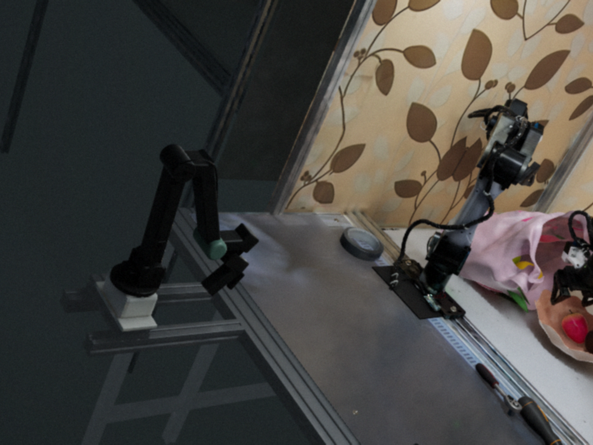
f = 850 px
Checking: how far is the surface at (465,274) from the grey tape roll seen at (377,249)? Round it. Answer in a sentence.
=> distance from the surface at (465,274) to the grey tape roll seen at (377,249) is roughly 25 cm
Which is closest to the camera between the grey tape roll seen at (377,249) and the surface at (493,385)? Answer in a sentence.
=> The nearer to the camera, of the grey tape roll seen at (377,249) and the surface at (493,385), is the surface at (493,385).
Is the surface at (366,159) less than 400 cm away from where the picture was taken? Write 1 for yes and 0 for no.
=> 1
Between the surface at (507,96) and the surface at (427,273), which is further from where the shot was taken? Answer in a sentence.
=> Seen from the camera, of the surface at (427,273) and the surface at (507,96) the further one is the surface at (507,96).
